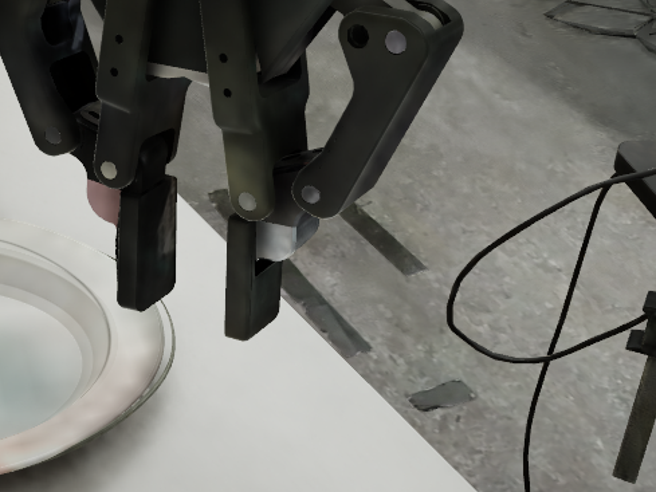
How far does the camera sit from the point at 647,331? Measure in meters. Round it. ~0.90 m
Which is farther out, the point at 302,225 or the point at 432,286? The point at 432,286
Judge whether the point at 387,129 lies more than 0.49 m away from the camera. No
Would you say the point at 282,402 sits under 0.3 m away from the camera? No
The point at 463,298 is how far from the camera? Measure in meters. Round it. ~2.10 m
